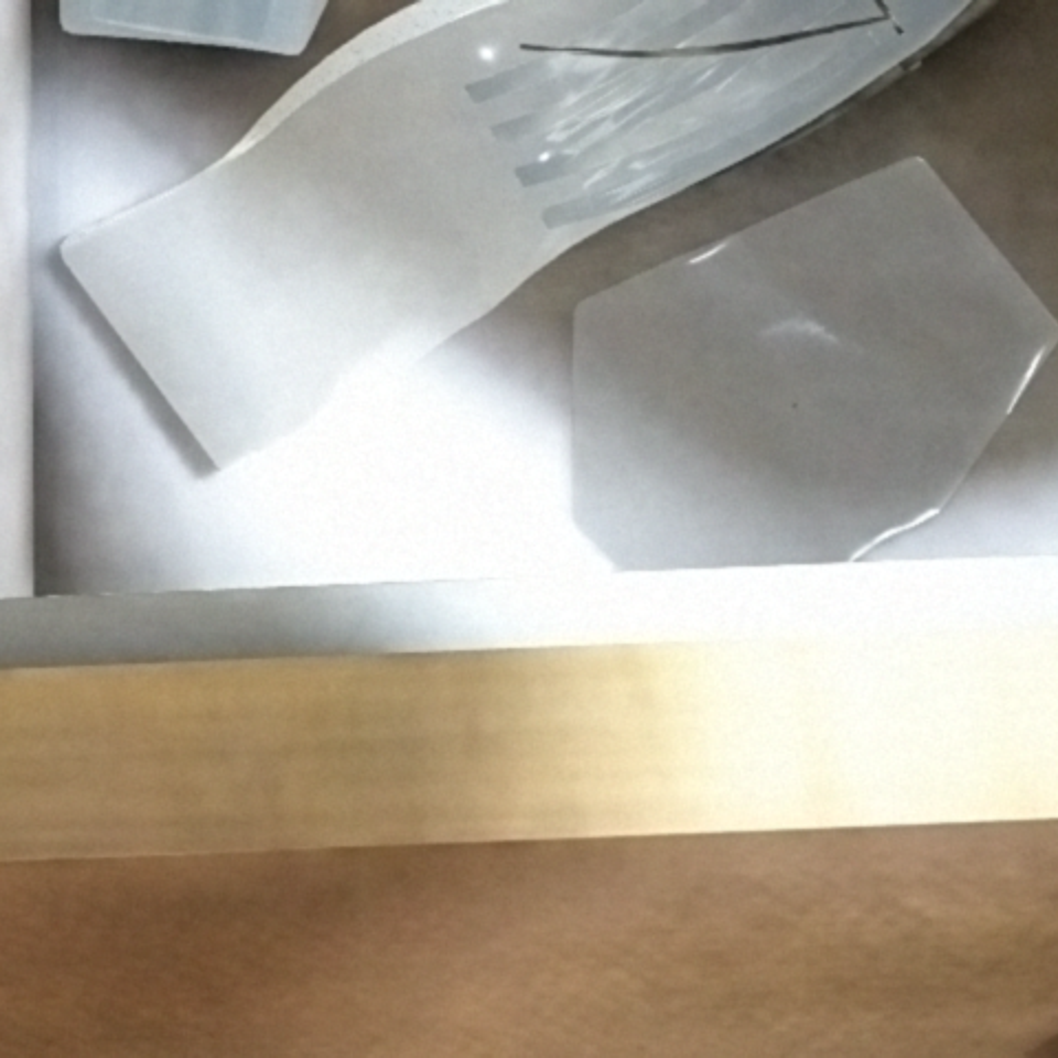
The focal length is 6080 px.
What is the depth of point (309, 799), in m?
0.543
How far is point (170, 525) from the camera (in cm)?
63.9
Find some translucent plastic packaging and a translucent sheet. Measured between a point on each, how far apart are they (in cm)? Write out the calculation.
Translucent plastic packaging: pixel (258, 241), depth ≈ 63.4 cm
Translucent sheet: pixel (907, 331), depth ≈ 63.8 cm
Gap across the image ≈ 6.8 cm
Depth gap = 63.8 − 63.4 = 0.4 cm
Straight-line distance = √(gap across the image² + depth gap²) = √(6.8² + 0.4²) = 6.8 cm
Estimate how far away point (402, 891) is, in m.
0.558
